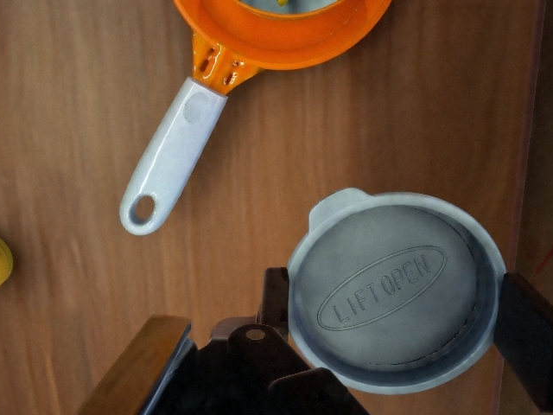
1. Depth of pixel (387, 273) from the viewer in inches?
6.5in
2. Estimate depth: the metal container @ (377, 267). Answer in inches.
6.5in
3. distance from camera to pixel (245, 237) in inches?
10.0in
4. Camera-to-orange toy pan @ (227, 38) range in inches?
8.4in
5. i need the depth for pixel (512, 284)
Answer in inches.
5.9in
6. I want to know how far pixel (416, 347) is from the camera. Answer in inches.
6.8in
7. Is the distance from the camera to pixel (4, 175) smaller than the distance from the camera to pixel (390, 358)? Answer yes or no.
no
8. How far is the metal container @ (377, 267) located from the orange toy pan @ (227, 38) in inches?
4.4in
